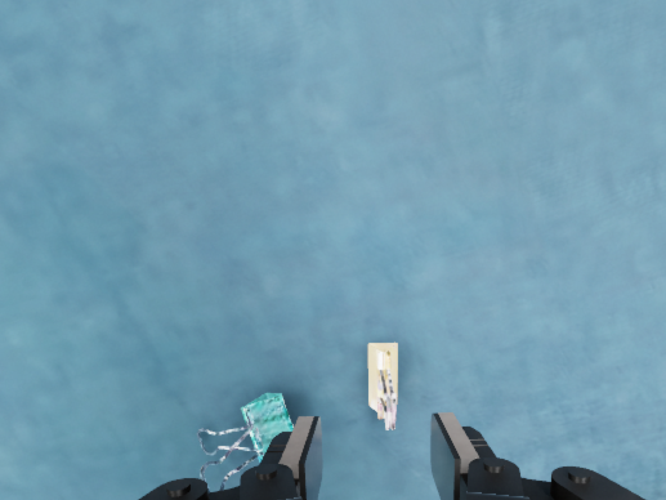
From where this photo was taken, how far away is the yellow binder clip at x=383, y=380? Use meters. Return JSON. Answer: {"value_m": 0.195}
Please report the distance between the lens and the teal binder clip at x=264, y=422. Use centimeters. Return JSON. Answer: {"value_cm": 21.6}
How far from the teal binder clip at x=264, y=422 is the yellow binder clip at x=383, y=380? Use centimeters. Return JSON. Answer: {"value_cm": 6.4}
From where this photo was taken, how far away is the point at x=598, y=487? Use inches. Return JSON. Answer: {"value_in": 3.5}
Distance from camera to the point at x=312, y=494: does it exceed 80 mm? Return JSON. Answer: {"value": true}
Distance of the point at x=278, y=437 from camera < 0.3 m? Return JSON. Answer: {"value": true}
